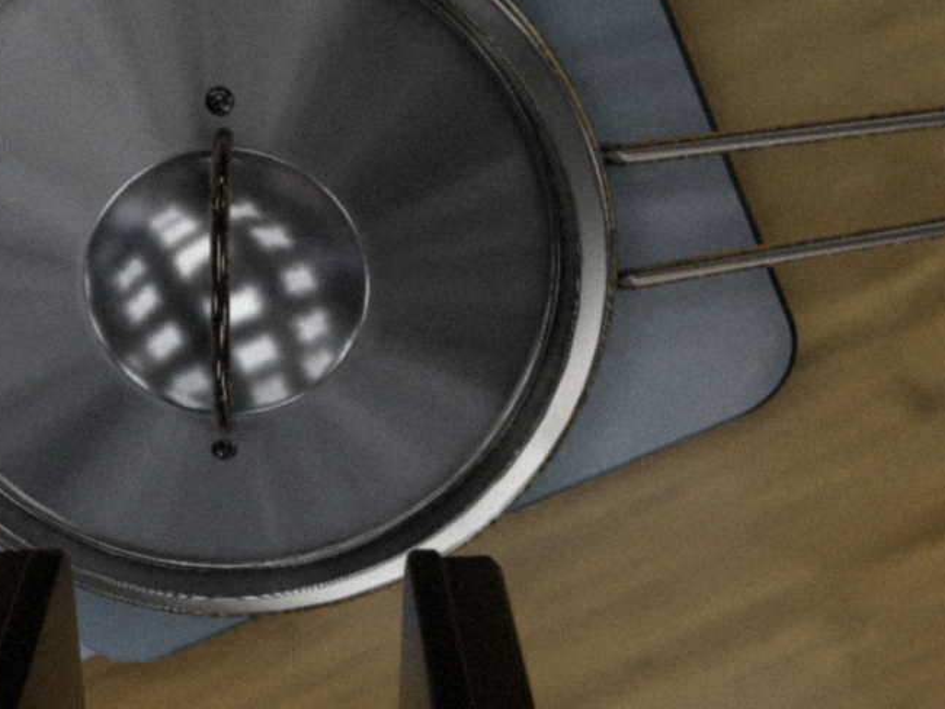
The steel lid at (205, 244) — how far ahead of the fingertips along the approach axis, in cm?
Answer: 10.7 cm
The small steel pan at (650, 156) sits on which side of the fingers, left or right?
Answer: right
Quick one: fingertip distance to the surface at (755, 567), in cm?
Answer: 20.5 cm
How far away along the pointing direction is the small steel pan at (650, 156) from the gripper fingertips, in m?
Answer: 0.101 m
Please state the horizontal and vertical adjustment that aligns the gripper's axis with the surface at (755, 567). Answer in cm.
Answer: 10.3 cm right and 9.7 cm down
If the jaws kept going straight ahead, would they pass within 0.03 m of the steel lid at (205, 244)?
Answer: yes
